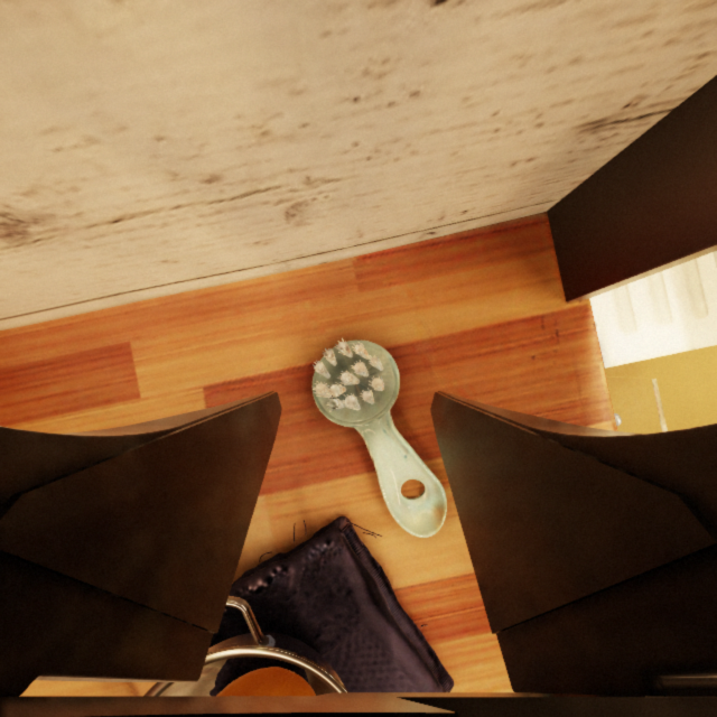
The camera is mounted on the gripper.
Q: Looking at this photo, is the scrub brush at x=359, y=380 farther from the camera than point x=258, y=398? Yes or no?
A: yes
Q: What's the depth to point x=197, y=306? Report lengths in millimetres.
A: 152
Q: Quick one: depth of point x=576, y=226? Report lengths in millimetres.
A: 137
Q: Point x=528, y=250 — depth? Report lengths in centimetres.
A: 15.3
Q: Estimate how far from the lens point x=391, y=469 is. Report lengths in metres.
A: 0.146
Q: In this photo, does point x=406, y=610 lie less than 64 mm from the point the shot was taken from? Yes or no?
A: no
